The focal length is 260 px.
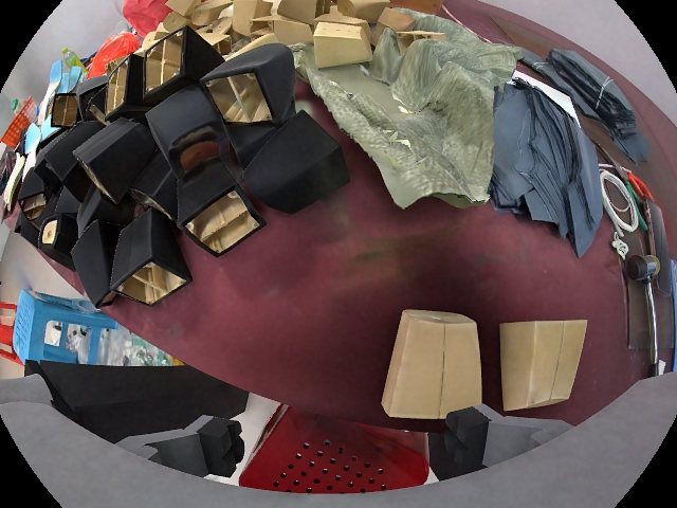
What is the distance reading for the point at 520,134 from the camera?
0.672 ft

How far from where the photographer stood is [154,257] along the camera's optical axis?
0.523ft

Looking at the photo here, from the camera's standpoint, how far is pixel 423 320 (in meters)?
0.147

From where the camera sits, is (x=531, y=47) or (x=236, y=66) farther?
(x=531, y=47)

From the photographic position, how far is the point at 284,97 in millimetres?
186

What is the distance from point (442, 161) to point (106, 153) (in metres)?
0.266

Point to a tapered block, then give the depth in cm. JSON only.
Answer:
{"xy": [436, 350], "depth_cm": 13.5}

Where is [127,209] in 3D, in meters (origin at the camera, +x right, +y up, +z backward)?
(-0.239, 0.051, -0.221)

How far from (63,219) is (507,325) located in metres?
0.477

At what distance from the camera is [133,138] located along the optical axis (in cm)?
16.2

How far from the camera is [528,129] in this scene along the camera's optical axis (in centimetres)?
20.4

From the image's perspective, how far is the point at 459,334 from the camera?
13.9 centimetres

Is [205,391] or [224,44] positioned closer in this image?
[224,44]

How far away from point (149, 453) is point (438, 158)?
0.210m

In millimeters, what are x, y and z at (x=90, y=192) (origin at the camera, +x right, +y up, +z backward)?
(-278, 69, -188)

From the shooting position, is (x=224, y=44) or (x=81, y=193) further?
(x=224, y=44)

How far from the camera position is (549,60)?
0.298 metres

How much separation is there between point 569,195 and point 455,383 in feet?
0.694
